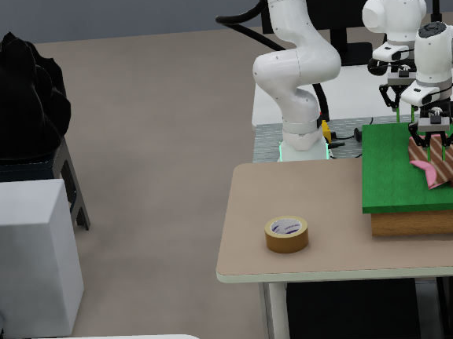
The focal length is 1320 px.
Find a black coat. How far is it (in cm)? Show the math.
Location: (15, 126)
Edges: (8, 31), (18, 159)
Size in the image = sqrt((18 - 8)**2 + (159 - 31)**2) = 128 px
Real size ~ 47.5 cm
Depth = focal length * real size / size in the image = 1320 * 47.5 / 128 = 489.8 cm
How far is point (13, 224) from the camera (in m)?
4.55
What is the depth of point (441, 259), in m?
3.26
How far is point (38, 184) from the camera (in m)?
4.79
